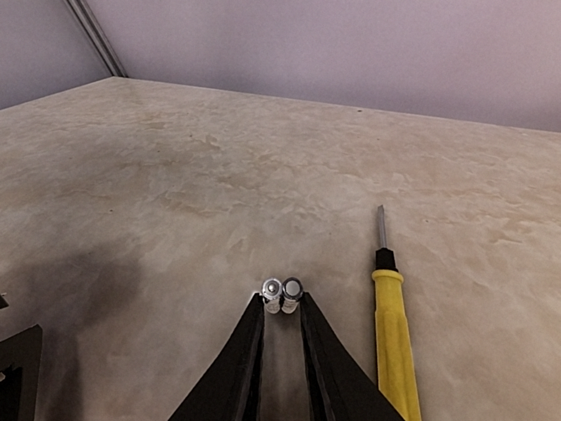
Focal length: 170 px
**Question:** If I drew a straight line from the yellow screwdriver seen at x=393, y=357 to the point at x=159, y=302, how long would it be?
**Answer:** ~14.7 centimeters

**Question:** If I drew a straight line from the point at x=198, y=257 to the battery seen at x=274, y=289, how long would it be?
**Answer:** ~8.9 centimeters

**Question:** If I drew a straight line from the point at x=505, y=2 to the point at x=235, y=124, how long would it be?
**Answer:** ~41.5 centimeters

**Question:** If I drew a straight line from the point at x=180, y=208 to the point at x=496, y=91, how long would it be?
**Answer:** ~53.5 centimeters

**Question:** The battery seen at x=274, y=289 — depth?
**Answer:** I'd estimate 7.8 centimeters.

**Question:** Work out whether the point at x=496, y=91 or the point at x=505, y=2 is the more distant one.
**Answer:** The point at x=496, y=91 lies farther out.

